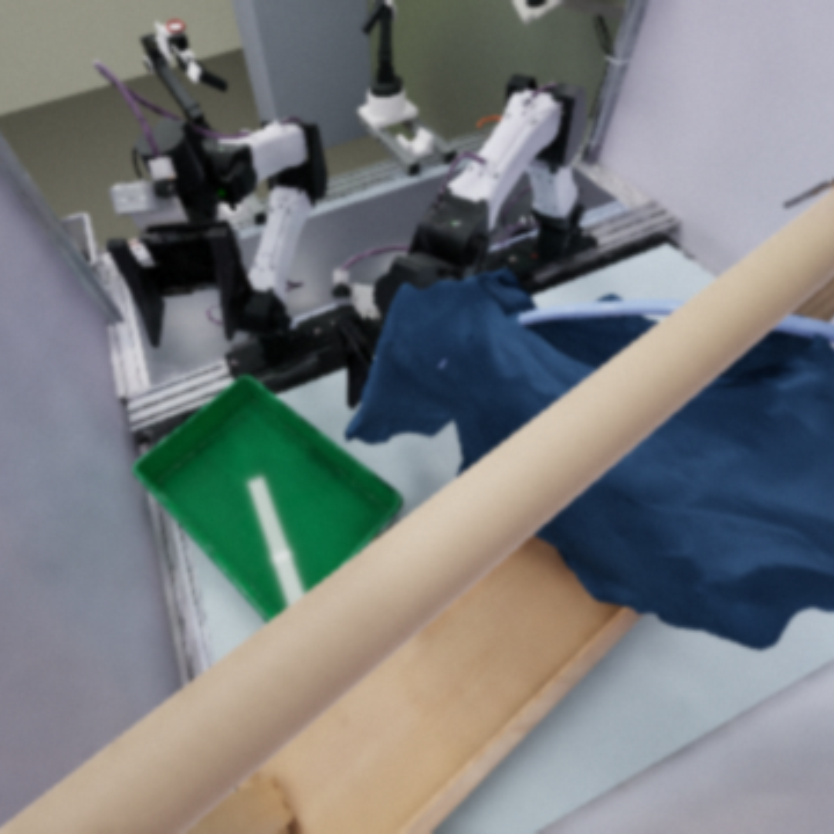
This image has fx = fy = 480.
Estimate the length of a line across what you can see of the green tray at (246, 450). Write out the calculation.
Real size ≈ 24.7 cm
Edge pixels: (201, 548), (326, 436)
Size in the image = √((326 - 201)² + (548 - 436)²) = 168 px
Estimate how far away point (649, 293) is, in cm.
94.3
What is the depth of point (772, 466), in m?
0.317
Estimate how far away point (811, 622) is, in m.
0.607
